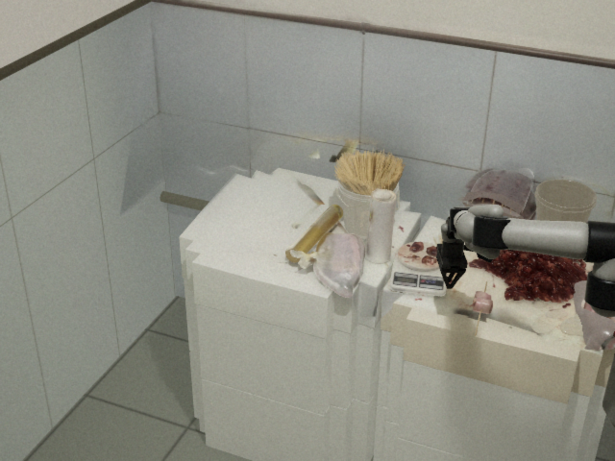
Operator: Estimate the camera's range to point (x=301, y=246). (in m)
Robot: 2.67
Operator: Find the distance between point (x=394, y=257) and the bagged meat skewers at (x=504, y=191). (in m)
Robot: 0.41
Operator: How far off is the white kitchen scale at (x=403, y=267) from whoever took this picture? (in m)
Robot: 2.62
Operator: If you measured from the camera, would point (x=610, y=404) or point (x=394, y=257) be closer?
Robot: point (x=610, y=404)
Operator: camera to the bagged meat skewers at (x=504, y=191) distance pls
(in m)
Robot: 2.74
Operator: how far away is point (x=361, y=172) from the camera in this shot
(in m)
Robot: 2.80
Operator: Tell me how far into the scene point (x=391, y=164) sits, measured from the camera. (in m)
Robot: 2.78
